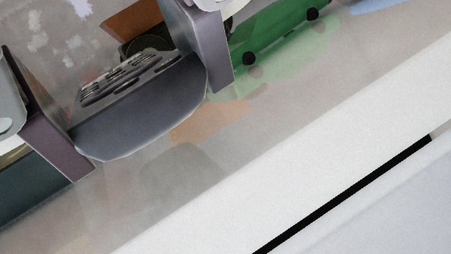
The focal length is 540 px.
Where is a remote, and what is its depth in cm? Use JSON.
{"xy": [138, 111], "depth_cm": 12.7}
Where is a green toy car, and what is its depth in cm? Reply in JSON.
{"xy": [287, 18], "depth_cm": 27.5}
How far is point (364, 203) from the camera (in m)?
0.141
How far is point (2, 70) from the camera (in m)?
0.090
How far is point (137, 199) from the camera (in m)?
0.167
